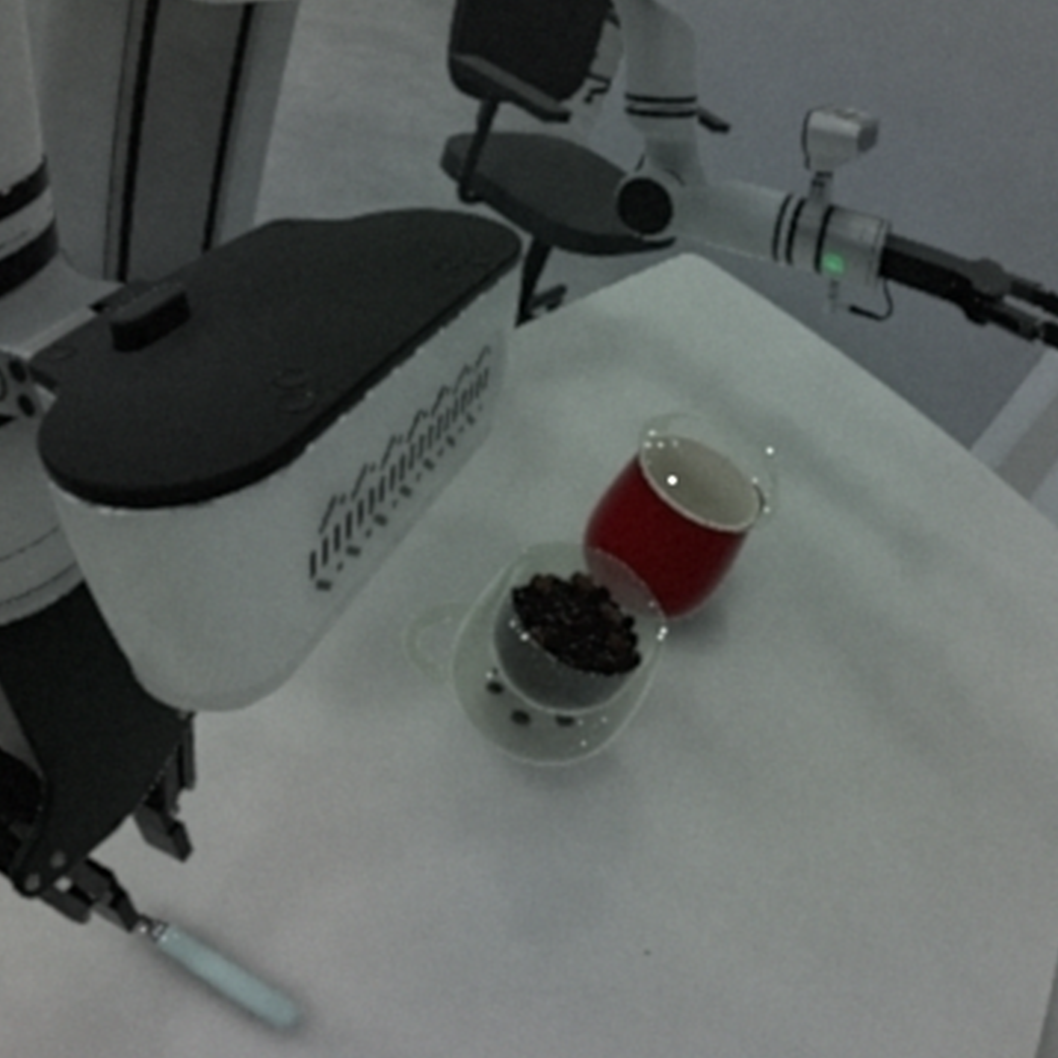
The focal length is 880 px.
How wide is the glass at (509, 666) from the gripper's point of view?
Options: 10.9 cm | 1.2 cm | 5.3 cm | 2.6 cm
10.9 cm
Is the spoon at (211, 967) farther from the camera than the clear glass dish, or is it the other way around?
Options: the clear glass dish | the spoon
the clear glass dish
How far is the spoon at (211, 967) from the clear glass dish at (669, 450)?
Options: 20.7 cm | 55.8 cm | 34.0 cm
34.0 cm
